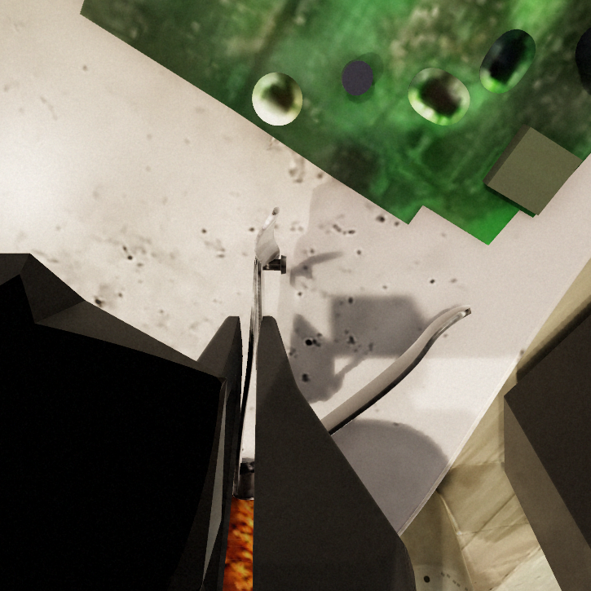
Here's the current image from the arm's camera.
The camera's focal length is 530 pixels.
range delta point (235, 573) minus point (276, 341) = 4.9 cm
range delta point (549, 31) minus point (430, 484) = -7.1 cm
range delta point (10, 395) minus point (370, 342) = -14.8 cm
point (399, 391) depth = 18.0 cm
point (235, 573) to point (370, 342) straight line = 8.5 cm
